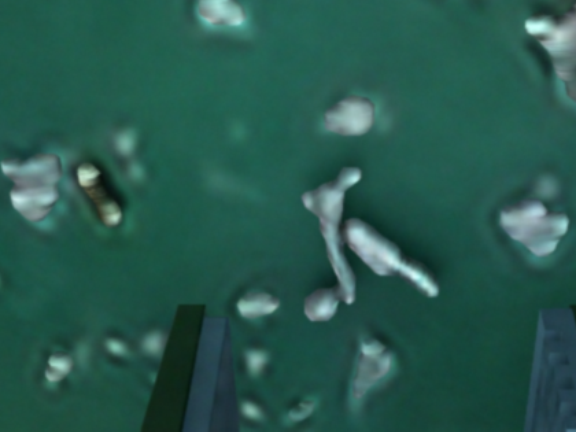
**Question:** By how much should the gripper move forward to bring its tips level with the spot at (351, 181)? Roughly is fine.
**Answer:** ~2 centimetres.

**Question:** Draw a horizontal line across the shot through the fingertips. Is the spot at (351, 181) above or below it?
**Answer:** Above.

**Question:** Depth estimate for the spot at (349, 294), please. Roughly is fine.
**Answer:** ~16 centimetres.

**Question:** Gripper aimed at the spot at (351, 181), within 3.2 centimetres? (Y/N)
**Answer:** Y.

